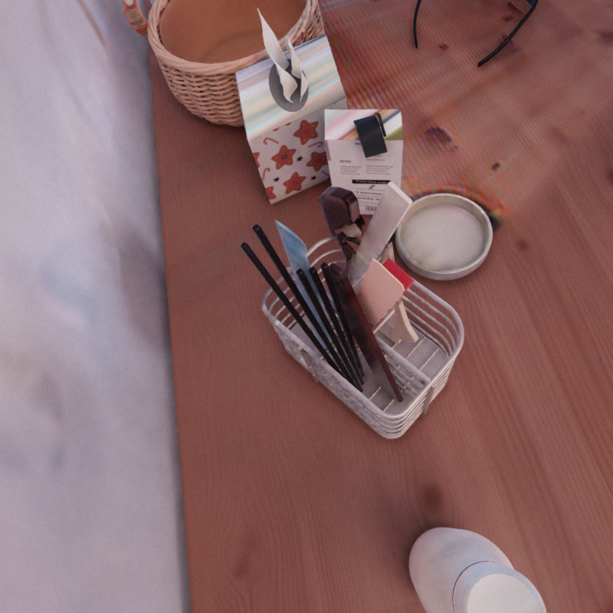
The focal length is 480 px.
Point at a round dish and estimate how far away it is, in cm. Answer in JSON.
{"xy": [458, 225], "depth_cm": 52.5}
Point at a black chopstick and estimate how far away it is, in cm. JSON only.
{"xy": [315, 273], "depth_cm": 30.0}
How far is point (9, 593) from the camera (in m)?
0.245
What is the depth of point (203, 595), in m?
0.421
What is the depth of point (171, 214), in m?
0.596
